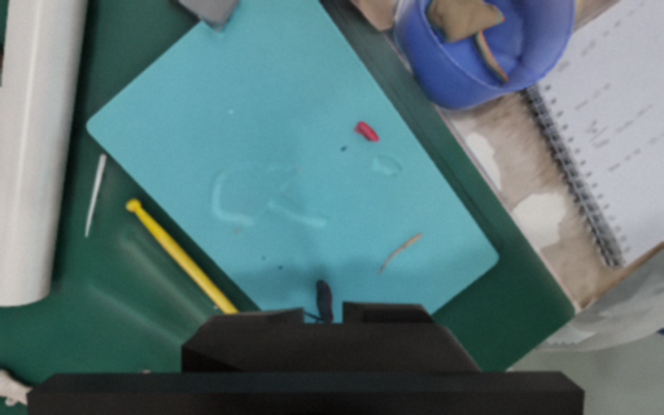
Please compare the spot at (55, 113) and the thin white stick located at (94, 199) and say which is nearer to the camera.

The spot at (55, 113) is nearer.

How far are the blue plastic container located at (472, 81) and the light blue board located at (260, 143) from each other?

The distance is about 11.3 cm.

Compute the depth of the light blue board located at (260, 143) in camera coordinates.

Depth: 16.0 cm.

